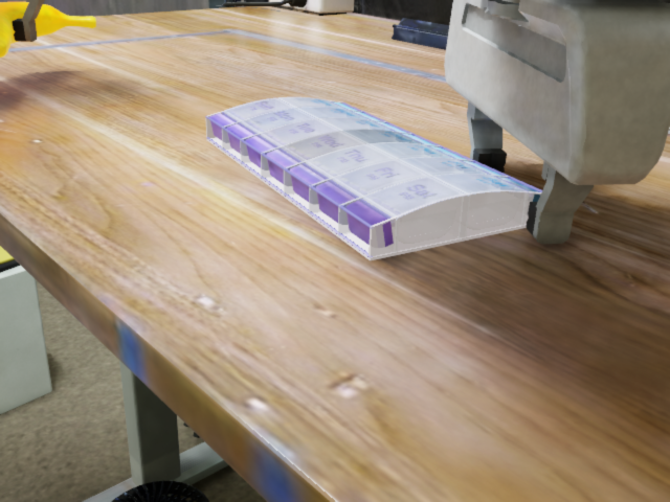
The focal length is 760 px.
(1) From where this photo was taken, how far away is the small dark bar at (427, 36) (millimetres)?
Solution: 937 millimeters
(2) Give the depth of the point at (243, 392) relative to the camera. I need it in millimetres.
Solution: 264 millimeters
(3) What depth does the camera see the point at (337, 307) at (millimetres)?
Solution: 321 millimeters
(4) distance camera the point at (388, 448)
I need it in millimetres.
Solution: 239 millimeters
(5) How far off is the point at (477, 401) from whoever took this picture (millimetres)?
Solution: 263 millimeters
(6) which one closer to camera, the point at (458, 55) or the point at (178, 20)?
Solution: the point at (458, 55)
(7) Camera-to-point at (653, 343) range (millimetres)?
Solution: 301 millimeters
